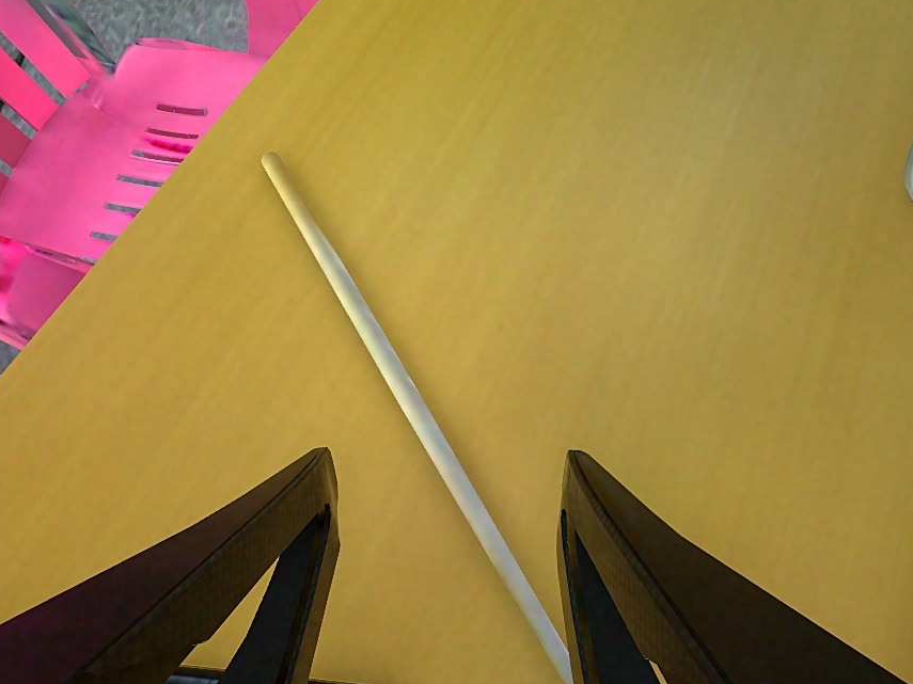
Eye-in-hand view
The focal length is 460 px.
Question: Figure out whether the spot at x=2, y=274 lies left or right of the hand.
Options: left | right
Answer: left

Question: you're the gripper. is the spot at x=22, y=318 less than 50cm from your fingertips?
Options: Yes | No
Answer: Yes

Question: Is the spot at x=461, y=505 positioned less than 3cm from the arm's fingertips?
Options: Yes | No
Answer: No

Question: If the end effector travels 10cm straight along where it's pointed, does it stop short of the spot at x=2, y=274?
Options: Yes | No
Answer: Yes

